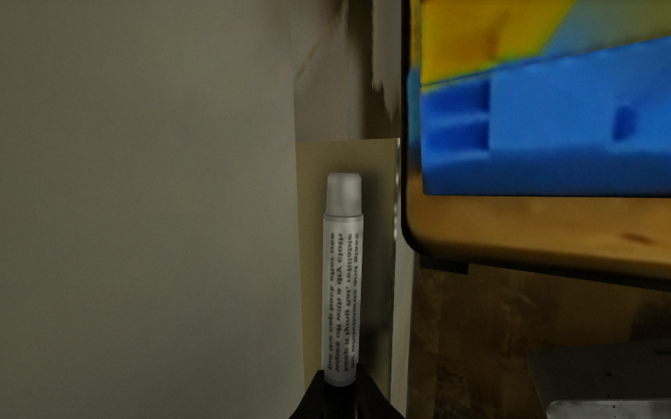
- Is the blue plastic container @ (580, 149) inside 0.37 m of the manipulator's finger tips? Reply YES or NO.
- YES
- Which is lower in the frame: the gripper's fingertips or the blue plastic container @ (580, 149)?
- the gripper's fingertips
